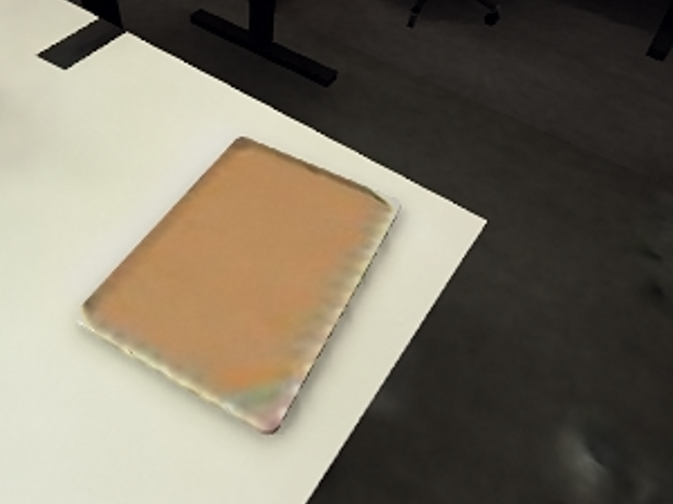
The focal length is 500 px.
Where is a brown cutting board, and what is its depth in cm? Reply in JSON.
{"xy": [263, 310], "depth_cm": 42.0}
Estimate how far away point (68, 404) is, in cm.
38.0
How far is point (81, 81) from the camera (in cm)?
60.1
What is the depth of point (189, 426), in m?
0.375
